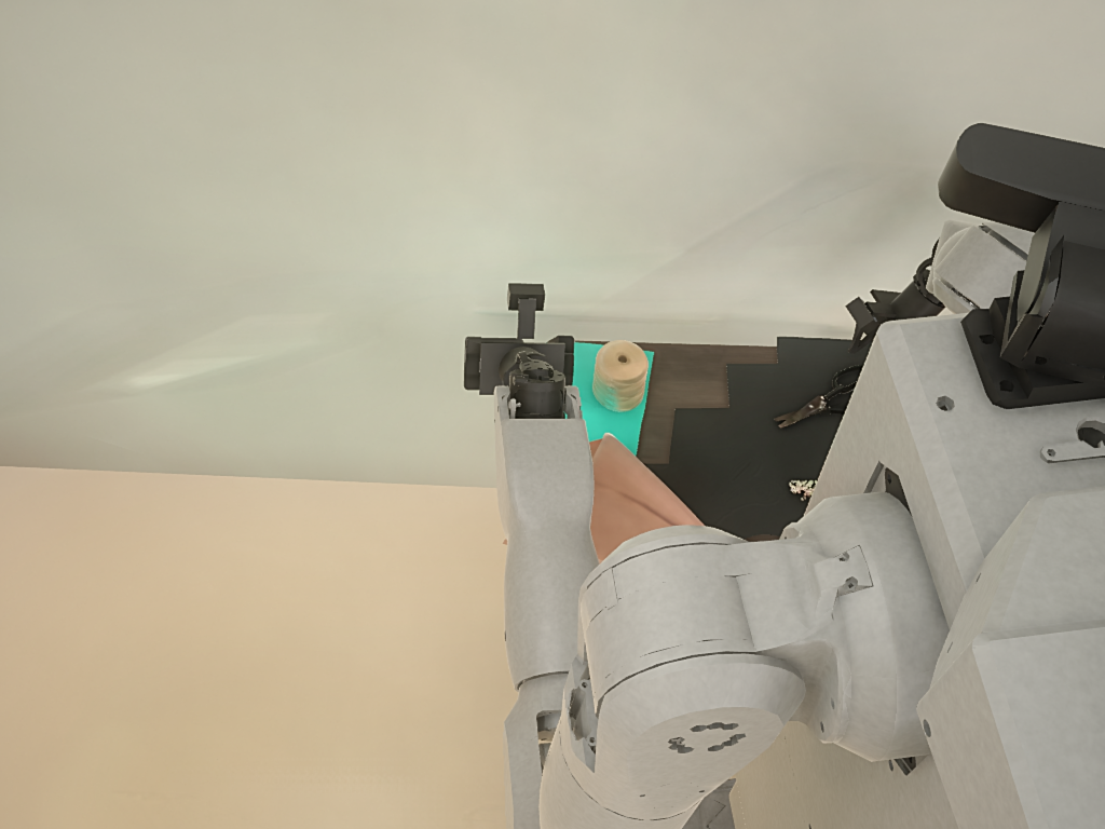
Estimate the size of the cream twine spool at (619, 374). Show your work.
True size ≈ 10.5 cm
Edge pixels: (614, 411), (625, 340)
Size in the image = √((625 - 614)² + (411 - 340)²) = 72 px
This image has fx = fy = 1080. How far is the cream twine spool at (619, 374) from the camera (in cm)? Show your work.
Distance = focal length × true size / size in the image = 1080 × 10.5 / 72 = 157.5 cm
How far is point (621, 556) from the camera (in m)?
0.624
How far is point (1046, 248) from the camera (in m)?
0.550
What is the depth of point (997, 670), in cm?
41.8
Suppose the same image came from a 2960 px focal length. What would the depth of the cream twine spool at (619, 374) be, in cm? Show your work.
Distance = focal length × true size / size in the image = 2960 × 10.5 / 72 = 431.7 cm
